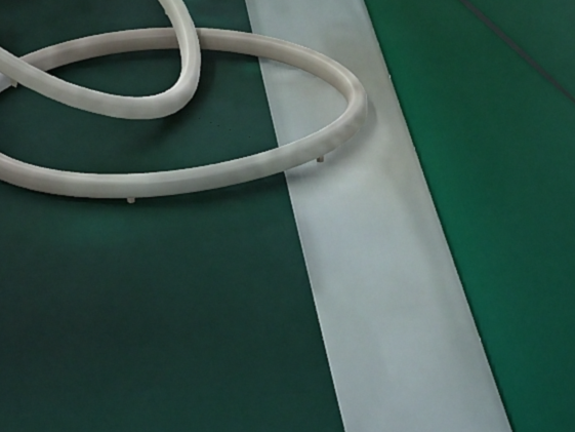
**Question:** quick q: the cream rubber ring seen at (82, 102) under 69 inches from the cam?
**Answer:** yep

**Question:** quick q: the point at (532, 149) under 54 inches from the cam?
**Answer:** yep

**Question:** quick q: the point at (551, 111) under 20 inches from the cam?
**Answer:** nope

**Question:** quick q: the point at (156, 116) under 30 inches from the cam?
**Answer:** nope

**Question:** quick q: the point at (117, 40) under 90 inches from the cam?
**Answer:** yep

